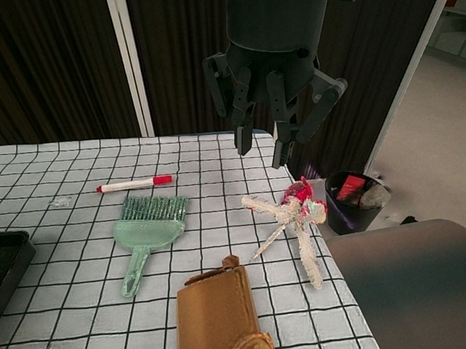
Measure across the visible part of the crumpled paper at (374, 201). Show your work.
Actual span ≈ 8.3 cm
Endpoints: (366, 192), (381, 208)
Apparent span = √((381 - 366)² + (208 - 192)²) = 22 px
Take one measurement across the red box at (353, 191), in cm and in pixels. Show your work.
Actual span ≈ 7.3 cm
Endpoints: (342, 188), (360, 194)
Apparent span = √((360 - 342)² + (194 - 188)²) = 19 px
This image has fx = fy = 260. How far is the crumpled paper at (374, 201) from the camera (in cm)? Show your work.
Depth = focal length × actual span / apparent span = 260 × 8.3 / 22 = 98.1 cm
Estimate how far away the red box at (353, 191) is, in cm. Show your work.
Depth = focal length × actual span / apparent span = 260 × 7.3 / 19 = 99.9 cm
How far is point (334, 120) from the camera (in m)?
1.07
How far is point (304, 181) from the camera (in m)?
0.49
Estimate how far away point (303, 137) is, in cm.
23.8
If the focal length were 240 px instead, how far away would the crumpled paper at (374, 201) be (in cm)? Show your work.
Depth = focal length × actual span / apparent span = 240 × 8.3 / 22 = 90.5 cm
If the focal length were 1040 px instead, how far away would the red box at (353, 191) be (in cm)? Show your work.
Depth = focal length × actual span / apparent span = 1040 × 7.3 / 19 = 399.6 cm
